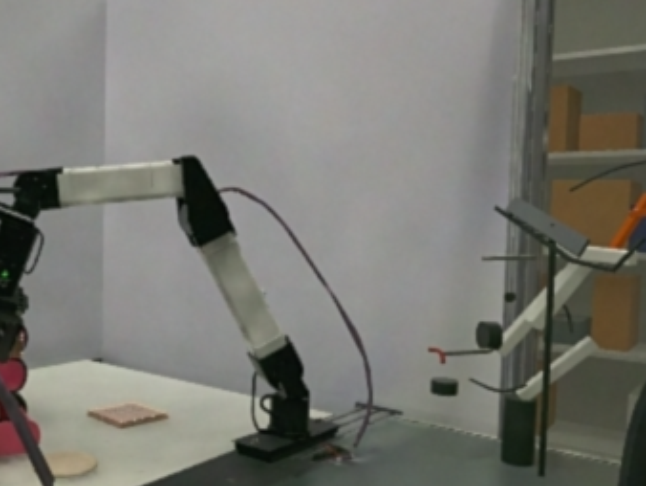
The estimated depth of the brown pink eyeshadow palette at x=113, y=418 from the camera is 1.20 m.
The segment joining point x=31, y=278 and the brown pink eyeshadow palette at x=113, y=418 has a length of 0.57 m.
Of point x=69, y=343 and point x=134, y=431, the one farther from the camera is point x=69, y=343.
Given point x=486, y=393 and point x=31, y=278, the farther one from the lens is point x=31, y=278.
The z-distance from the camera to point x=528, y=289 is 1.29 m.
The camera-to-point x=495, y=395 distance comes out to 1.31 m.
